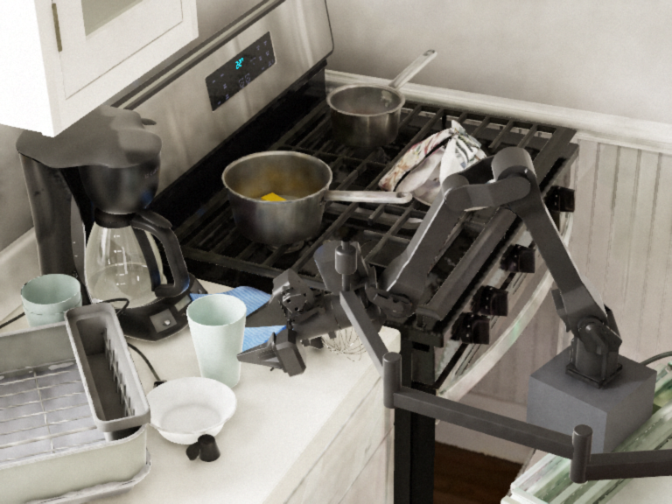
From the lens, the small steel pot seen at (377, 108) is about 2.8 m away.
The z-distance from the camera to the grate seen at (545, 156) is 2.6 m.
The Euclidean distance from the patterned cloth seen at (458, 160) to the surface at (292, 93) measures 0.5 m.
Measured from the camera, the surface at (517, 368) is 2.7 m away.
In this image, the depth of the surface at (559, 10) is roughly 2.8 m.
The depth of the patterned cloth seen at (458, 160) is 2.5 m.
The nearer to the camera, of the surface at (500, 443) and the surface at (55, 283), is the surface at (55, 283).
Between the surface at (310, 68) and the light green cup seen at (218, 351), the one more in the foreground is the light green cup seen at (218, 351).
